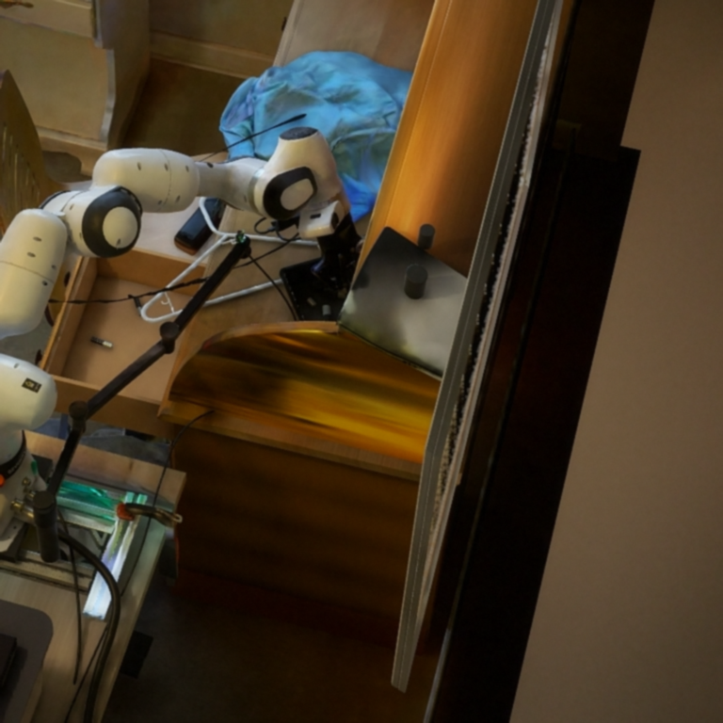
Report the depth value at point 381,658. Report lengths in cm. approximately 518 centimeters
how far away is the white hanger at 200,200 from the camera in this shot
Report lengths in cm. approximately 478 centimeters
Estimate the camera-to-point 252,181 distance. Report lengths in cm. approximately 445 centimeters
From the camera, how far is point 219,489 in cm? approximately 478 centimeters
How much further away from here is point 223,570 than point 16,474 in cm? approximately 76 centimeters
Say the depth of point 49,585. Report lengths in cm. approximately 438 centimeters
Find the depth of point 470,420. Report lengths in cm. approximately 398 centimeters
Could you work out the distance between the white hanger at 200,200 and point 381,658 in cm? approximately 106 centimeters
